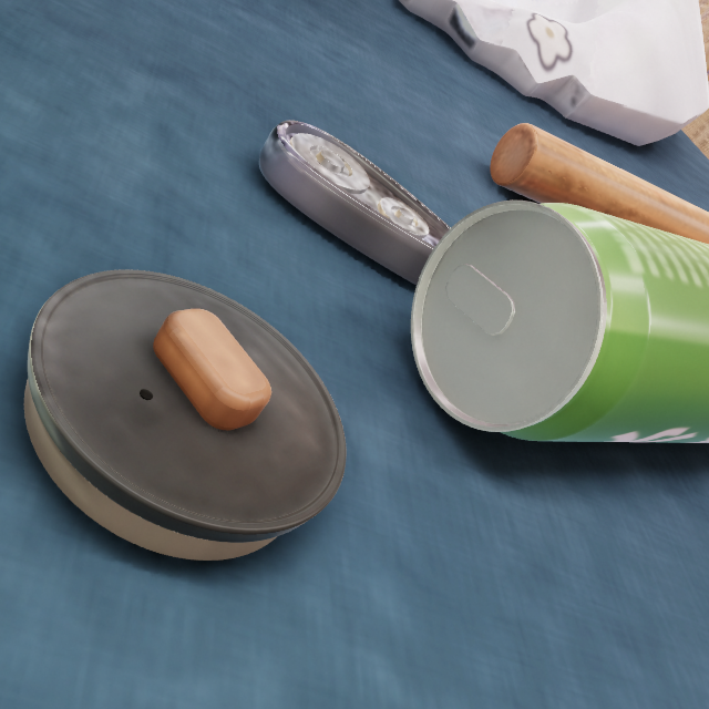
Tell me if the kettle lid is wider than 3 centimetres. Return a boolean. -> True
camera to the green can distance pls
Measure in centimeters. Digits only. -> 17.4
